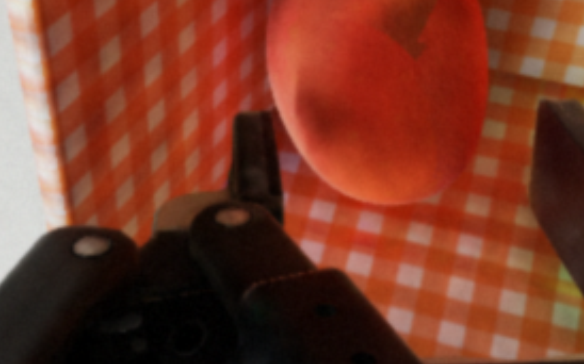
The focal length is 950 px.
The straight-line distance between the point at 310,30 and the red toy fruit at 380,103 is 2 cm.
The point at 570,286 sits 20 cm from the camera.
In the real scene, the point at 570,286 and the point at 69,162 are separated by 11 cm, point to point.
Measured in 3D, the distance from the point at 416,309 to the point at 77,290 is 10 cm.
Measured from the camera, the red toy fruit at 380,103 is 17 cm away.
